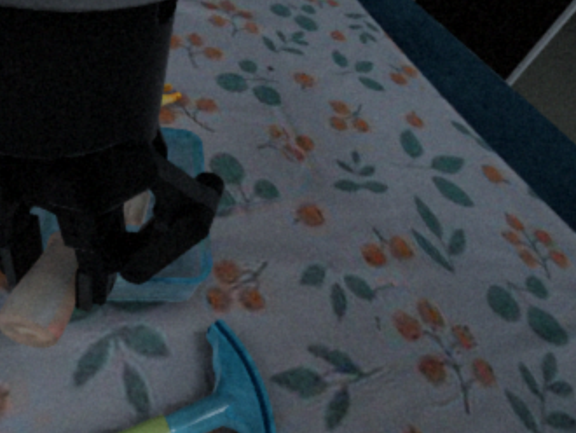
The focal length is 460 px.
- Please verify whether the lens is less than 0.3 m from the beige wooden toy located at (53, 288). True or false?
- True
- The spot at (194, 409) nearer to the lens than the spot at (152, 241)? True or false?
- False
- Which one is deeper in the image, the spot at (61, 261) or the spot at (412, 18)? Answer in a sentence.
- I'd go with the spot at (412, 18).
